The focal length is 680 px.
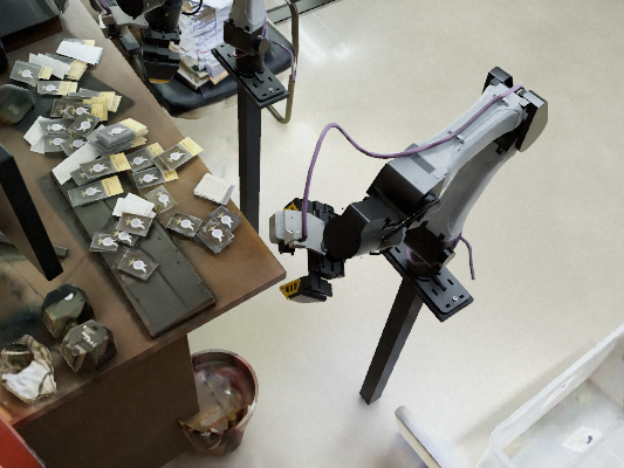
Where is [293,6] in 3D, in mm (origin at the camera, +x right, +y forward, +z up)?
(-55, 2001, 667)

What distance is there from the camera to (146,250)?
1.26 meters

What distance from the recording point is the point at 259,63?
1.51m

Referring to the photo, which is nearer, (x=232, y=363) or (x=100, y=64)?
(x=100, y=64)

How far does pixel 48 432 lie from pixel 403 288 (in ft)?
2.31

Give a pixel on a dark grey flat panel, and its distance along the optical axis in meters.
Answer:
(172, 288), 1.223 meters

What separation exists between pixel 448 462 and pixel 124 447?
698mm

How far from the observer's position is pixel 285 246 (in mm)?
935

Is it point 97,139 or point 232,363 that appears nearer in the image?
point 97,139

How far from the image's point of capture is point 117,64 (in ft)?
5.07

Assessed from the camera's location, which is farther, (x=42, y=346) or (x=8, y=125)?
(x=8, y=125)

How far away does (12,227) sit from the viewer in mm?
1068

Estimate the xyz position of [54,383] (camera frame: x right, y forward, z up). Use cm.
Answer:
(-41.6, 111.4, -24.1)

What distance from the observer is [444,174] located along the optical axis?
89.4 centimetres

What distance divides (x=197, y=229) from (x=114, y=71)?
0.48m

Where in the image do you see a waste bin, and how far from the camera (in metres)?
[218,370], 1.655 metres

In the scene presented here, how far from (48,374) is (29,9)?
2.887ft

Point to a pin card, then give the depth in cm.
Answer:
(90, 171), 133.7 cm

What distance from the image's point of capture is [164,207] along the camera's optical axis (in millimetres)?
1337

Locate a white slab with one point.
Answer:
(431,455)

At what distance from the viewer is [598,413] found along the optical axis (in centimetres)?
188.8
